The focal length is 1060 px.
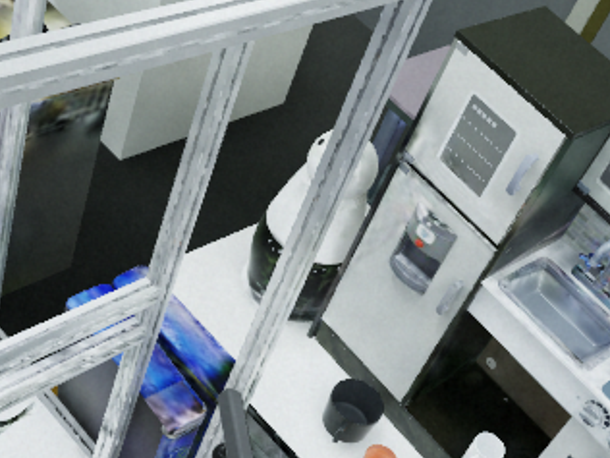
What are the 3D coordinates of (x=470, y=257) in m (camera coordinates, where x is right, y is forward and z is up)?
(0.330, 2.106, -0.057)

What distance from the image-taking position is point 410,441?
241.6cm

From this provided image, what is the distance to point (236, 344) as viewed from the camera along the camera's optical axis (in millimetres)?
2471

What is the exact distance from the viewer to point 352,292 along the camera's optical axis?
2.394 m

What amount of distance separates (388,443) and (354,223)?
509mm

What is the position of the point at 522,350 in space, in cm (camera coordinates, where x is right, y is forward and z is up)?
(43.4, 209.1, -24.2)

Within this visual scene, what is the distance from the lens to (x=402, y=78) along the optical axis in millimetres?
2599

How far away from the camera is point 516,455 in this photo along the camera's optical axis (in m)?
2.388

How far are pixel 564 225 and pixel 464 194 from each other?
11.05 inches

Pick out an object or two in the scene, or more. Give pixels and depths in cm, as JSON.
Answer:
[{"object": "fridge door", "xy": [398, 329], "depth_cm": 231.9}, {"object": "freezer door", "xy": [464, 114], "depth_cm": 201.2}]

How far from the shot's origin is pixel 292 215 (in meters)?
2.404

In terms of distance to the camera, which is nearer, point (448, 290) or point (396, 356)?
point (448, 290)

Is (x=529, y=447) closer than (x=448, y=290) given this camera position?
No

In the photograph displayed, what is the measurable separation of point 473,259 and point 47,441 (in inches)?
38.81

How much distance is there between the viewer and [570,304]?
85.29 inches

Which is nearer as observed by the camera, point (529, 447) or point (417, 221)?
point (417, 221)

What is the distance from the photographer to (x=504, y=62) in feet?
6.358

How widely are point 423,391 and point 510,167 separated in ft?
2.182
